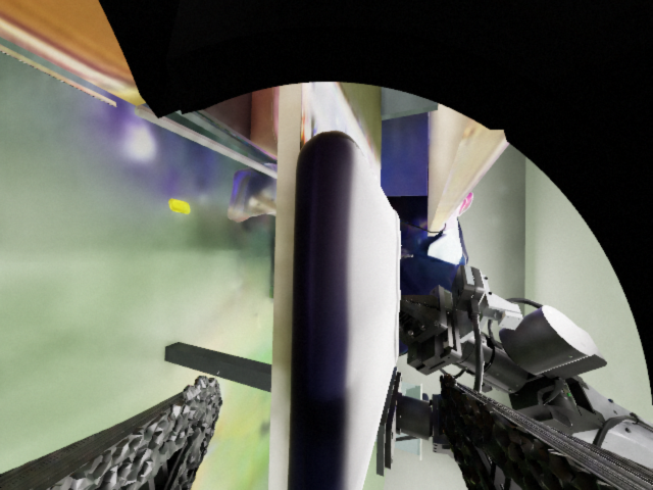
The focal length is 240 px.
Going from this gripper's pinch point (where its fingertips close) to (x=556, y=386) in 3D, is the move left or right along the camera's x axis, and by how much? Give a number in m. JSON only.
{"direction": "right", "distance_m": 0.261}

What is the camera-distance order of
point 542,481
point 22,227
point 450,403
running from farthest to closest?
point 22,227 → point 450,403 → point 542,481

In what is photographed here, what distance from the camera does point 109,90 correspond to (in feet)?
0.415

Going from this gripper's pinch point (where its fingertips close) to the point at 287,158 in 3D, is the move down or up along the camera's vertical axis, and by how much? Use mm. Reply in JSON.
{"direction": "up", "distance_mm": 97}

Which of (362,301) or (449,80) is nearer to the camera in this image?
(449,80)

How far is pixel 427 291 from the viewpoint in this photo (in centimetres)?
73.2

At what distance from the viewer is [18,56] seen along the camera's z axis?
95mm

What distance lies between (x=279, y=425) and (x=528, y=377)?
334 mm

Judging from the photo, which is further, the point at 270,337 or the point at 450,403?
the point at 270,337

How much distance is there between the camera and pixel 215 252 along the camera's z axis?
874 millimetres

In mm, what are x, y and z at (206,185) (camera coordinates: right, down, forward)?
(-423, -210, 833)

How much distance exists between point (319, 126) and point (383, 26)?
0.416 ft

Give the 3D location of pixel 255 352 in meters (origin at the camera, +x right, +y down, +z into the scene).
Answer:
(-0.328, 0.498, 1.093)

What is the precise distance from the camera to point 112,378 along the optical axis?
58.6cm

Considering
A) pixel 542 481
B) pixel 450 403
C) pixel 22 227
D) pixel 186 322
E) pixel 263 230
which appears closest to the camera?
pixel 542 481

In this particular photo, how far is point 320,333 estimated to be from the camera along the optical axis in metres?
0.087

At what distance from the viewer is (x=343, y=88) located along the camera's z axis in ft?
0.540

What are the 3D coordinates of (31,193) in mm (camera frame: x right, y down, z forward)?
(-575, -100, 460)

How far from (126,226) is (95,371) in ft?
1.148

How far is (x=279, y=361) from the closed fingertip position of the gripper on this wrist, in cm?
2.9

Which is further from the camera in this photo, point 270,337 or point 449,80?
point 270,337

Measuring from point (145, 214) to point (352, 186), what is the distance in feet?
2.484

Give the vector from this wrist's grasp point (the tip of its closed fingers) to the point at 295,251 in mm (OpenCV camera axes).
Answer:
(-13, -54, 3)

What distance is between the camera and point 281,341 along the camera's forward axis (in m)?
0.109

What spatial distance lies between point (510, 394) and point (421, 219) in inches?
25.13

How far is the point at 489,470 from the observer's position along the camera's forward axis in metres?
0.069
